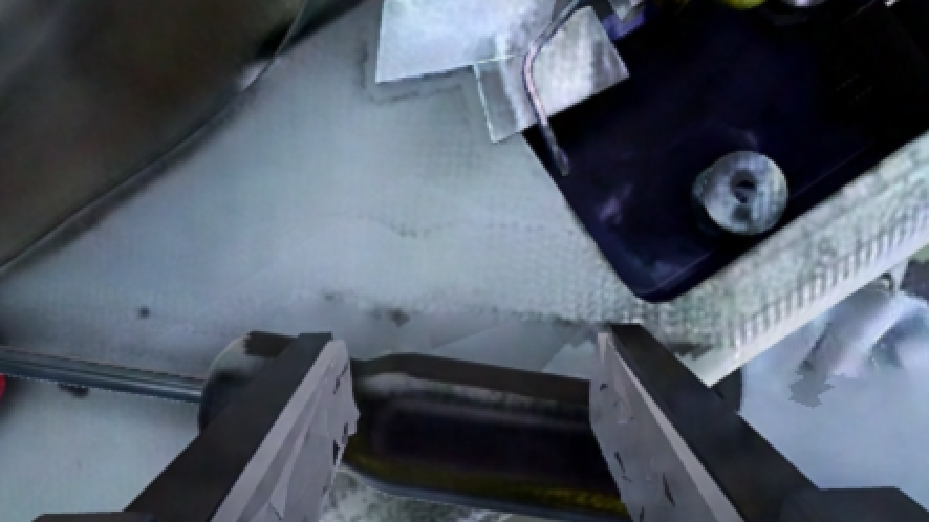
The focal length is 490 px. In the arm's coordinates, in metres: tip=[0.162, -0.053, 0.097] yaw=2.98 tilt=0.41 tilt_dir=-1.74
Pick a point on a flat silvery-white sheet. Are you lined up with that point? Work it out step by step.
Flat silvery-white sheet: at (510, 11)
Going straight down, the gripper lands at: (472, 369)
Gap right in the picture: about 0.012 m
Gap up in the picture: about 0.086 m
Picture right, in the arm's axes = (cos(yaw), sin(yaw)) = (cos(2.98), sin(2.98)) = (-0.987, 0.161)
Picture up, in the arm's axes = (-sin(yaw), cos(yaw)) = (-0.161, -0.987)
Move = gap right * picture right + gap up * picture up = 0.012 * (-0.987, 0.161) + 0.086 * (-0.161, -0.987) = (-0.026, -0.083) m
Target = tip + move = (0.162, -0.053) + (-0.026, -0.083) = (0.136, -0.136) m
Length of the move = sqrt((-0.026)^2 + (-0.083)^2) = 0.087 m
Lined up (within 0.02 m)? 0.087 >= 0.02, so no
